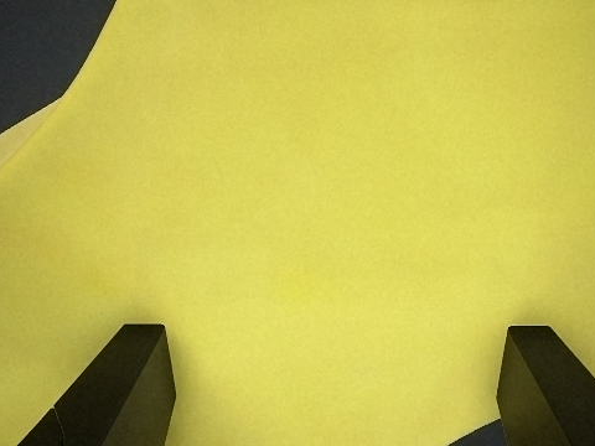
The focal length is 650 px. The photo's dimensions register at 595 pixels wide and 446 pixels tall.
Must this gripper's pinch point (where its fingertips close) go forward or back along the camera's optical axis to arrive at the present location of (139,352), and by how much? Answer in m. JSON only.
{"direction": "back", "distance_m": 0.020}

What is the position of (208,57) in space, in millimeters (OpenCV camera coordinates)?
(-12, -23, 93)

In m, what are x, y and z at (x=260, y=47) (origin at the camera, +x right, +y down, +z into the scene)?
(-0.005, -0.025, 0.092)

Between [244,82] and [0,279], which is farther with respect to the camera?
[0,279]

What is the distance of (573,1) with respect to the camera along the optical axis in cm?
8.6

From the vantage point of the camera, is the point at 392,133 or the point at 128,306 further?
the point at 128,306

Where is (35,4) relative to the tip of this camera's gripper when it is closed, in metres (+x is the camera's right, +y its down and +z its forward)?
(-0.118, -0.109, 0.149)

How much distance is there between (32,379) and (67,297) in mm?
23

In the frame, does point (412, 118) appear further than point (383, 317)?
No

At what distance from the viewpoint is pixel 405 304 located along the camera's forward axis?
0.12 meters

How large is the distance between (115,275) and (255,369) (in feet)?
0.10

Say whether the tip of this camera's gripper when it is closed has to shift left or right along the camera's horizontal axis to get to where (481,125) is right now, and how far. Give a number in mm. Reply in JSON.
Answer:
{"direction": "right", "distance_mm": 20}

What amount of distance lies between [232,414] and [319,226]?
4.8 centimetres

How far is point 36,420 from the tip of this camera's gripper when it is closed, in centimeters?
6.4

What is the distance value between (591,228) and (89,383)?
0.281 feet

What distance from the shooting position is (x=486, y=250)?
108 millimetres

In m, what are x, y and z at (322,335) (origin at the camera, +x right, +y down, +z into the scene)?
(0.005, 0.021, 0.120)

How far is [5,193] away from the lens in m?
0.11

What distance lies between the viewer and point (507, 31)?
3.48 inches

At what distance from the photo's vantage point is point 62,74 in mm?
292

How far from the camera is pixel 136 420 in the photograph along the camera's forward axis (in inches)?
4.36

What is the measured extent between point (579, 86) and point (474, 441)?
10.93 inches

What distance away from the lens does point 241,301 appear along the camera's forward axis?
0.383 feet

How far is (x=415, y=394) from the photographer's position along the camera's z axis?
127 millimetres

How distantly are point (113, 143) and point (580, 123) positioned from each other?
0.07 m
